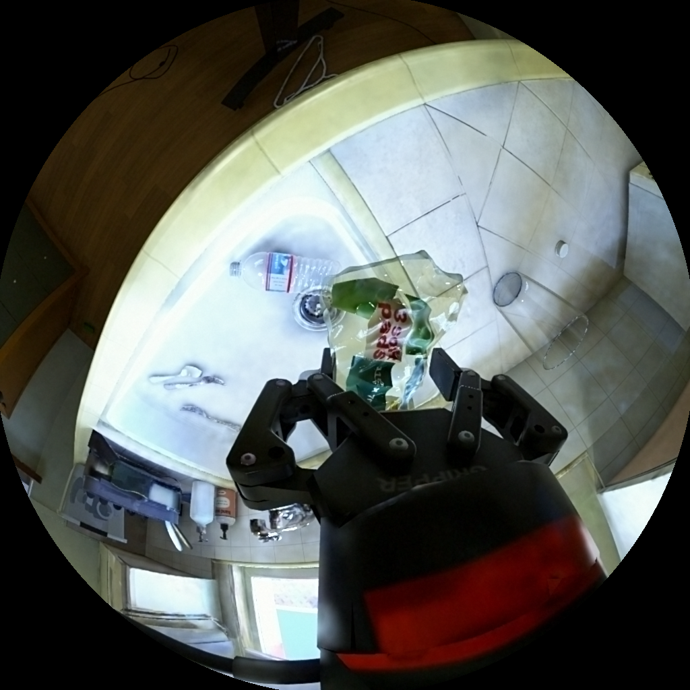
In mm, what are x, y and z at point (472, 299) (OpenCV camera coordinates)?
(181, -64, 306)

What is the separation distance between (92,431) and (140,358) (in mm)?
373

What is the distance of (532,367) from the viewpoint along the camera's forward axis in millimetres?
414

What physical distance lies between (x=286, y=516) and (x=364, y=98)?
72.1 cm

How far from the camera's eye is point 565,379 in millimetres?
351

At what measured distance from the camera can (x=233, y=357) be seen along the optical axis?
526 mm

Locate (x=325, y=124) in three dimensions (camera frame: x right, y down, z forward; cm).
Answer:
(-1.7, -19.0, 14.8)

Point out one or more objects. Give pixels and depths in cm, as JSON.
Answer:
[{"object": "clear drinking glass", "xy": [548, 325], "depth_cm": 20.1}, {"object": "clear plastic bottle", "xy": [285, 267], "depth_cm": 35.4}, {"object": "tap spout", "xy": [261, 527], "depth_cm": 28.5}, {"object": "white soap bottle", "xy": [201, 509], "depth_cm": 51.0}, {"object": "dish rack", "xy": [157, 508], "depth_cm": 41.5}]

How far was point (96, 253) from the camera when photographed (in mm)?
752

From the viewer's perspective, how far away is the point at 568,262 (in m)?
0.28

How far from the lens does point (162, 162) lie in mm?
627

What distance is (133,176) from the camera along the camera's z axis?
2.003ft

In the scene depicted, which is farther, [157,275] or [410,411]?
[157,275]

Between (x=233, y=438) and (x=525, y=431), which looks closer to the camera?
(x=525, y=431)

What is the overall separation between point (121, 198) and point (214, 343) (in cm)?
106.2

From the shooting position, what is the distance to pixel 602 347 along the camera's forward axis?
0.32 m

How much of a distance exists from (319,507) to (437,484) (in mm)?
39

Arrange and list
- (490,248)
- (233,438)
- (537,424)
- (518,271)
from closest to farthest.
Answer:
(537,424)
(490,248)
(518,271)
(233,438)
